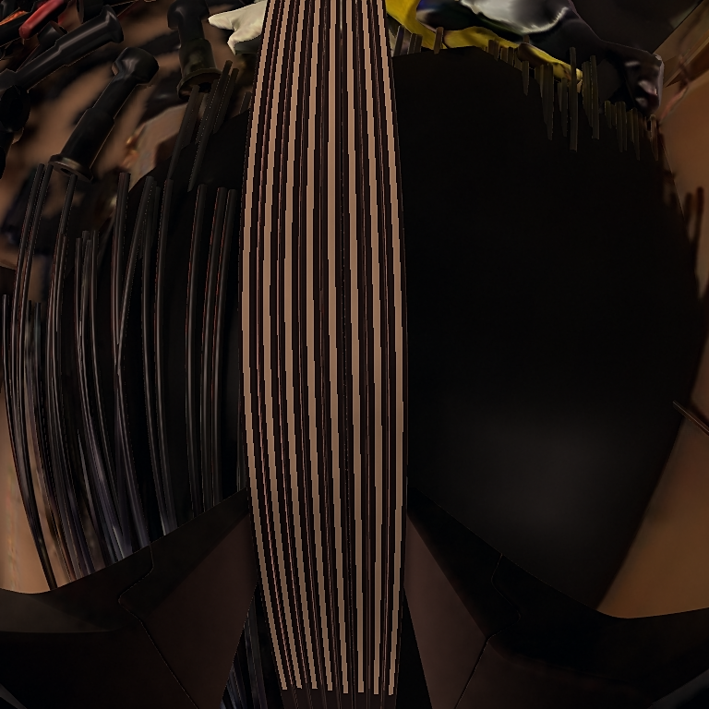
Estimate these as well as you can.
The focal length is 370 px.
Which object lies further away from the lens, point (x=105, y=422) or the rod at (x=358, y=654)?

point (x=105, y=422)

Which object lies further away from the lens, point (x=62, y=155) or point (x=255, y=485)?

point (x=62, y=155)

In this picture, how far from the camera is point (x=415, y=347)?

approximately 125 millimeters

From the camera, how far is point (x=207, y=285)?

approximately 118 millimeters

How far back from the lens is point (x=461, y=110)?

approximately 133 millimeters

Determine whether point (x=80, y=485) is positioned at a distance of less than 100 millimeters from the camera. True or false?

false

